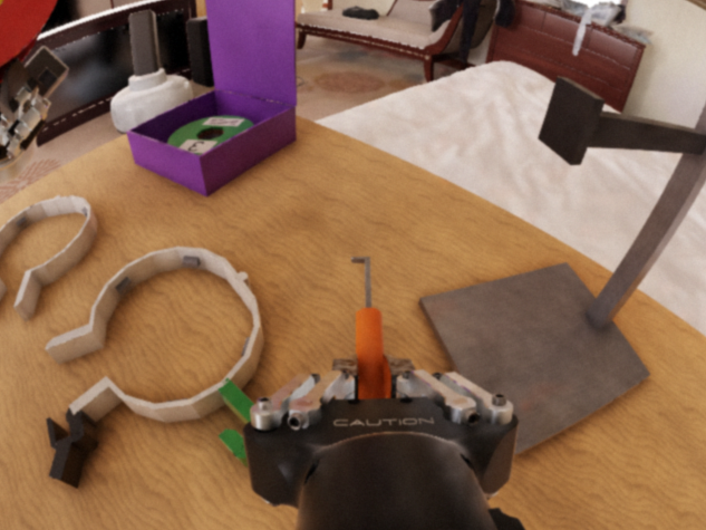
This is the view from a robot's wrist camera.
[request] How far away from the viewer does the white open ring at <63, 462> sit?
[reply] 17.7 centimetres.
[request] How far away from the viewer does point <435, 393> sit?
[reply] 13.0 centimetres.
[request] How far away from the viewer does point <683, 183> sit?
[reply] 19.0 centimetres.
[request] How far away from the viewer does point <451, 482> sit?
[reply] 6.8 centimetres.
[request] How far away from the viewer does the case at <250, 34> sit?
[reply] 44.6 centimetres.
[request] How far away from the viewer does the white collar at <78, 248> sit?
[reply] 33.4 centimetres.
